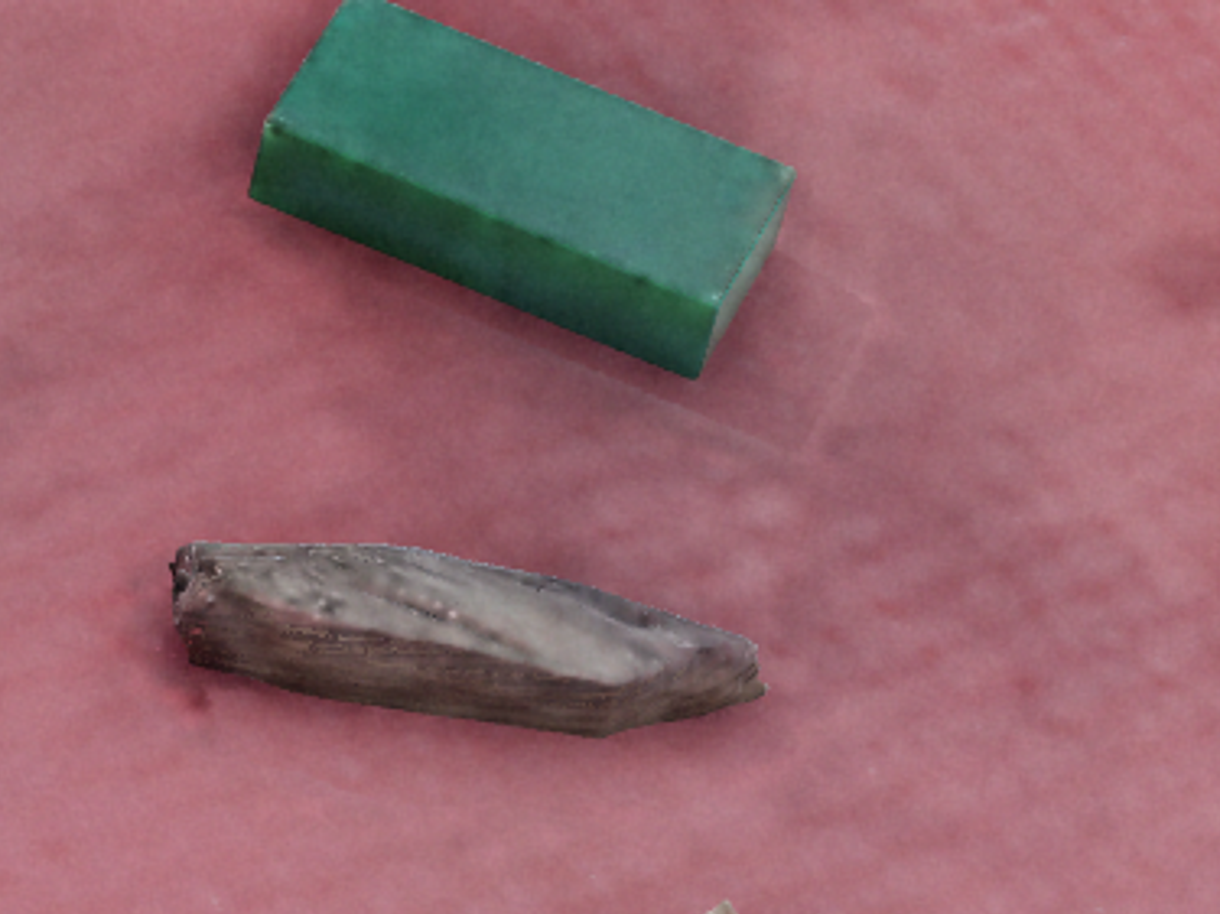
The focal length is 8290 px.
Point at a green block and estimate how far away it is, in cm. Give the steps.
Pixel: (505, 216)
Edge pixels: (286, 87), (754, 279)
Apparent size = sqrt((754 - 286)^2 + (279 - 87)^2) = 506 px
Real size: about 6.3 cm
Depth = focal length * real size / apparent size = 8290 * 6.3 / 506 = 103.2 cm
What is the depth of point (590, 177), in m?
1.033
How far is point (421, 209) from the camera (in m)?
1.029
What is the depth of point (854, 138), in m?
1.067
